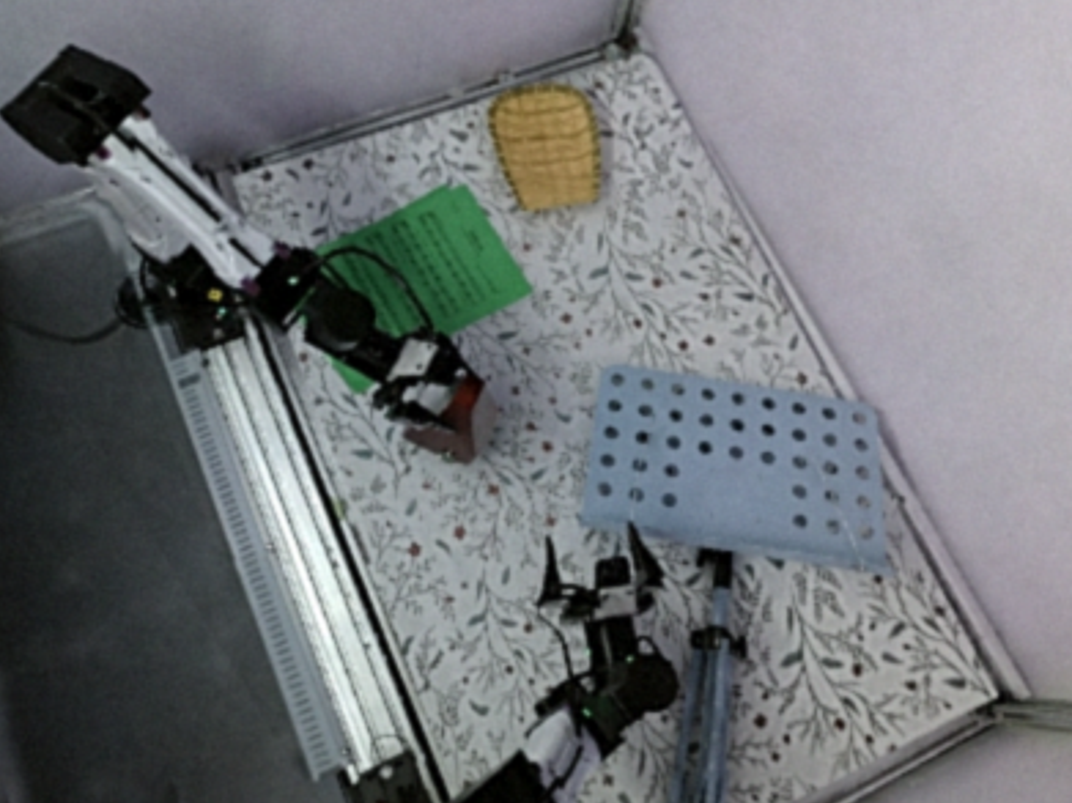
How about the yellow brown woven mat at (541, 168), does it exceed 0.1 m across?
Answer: yes
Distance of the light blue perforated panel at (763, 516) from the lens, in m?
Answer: 1.009 m
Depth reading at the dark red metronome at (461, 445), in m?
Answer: 0.974 m
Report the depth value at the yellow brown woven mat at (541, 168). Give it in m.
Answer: 1.185 m
